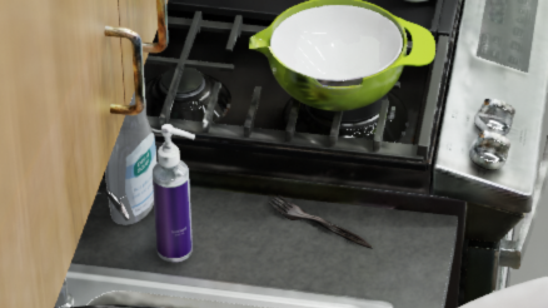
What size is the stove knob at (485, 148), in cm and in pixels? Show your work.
Actual size: about 5.0 cm
Endpoints: (472, 142), (506, 158)
Size in the image = sqrt((506 - 472)^2 + (158 - 142)^2) = 38 px
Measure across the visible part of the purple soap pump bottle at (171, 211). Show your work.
Actual size: about 4.6 cm
Endpoints: (155, 213), (191, 210)
Size in the image = sqrt((191 - 155)^2 + (213 - 210)^2) = 36 px
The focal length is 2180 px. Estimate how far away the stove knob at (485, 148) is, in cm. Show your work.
Distance from the camera = focal length * actual size / size in the image = 2180 * 5.0 / 38 = 286.8 cm
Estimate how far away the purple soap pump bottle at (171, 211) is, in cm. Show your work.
Distance from the camera = focal length * actual size / size in the image = 2180 * 4.6 / 36 = 278.6 cm
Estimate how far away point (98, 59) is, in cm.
212.5
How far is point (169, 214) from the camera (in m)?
2.799
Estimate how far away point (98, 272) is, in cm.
284.1
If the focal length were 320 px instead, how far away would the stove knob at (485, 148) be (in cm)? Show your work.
Distance from the camera = focal length * actual size / size in the image = 320 * 5.0 / 38 = 42.1 cm
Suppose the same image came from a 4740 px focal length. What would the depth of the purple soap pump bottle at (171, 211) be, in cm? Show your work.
Distance from the camera = focal length * actual size / size in the image = 4740 * 4.6 / 36 = 605.7 cm
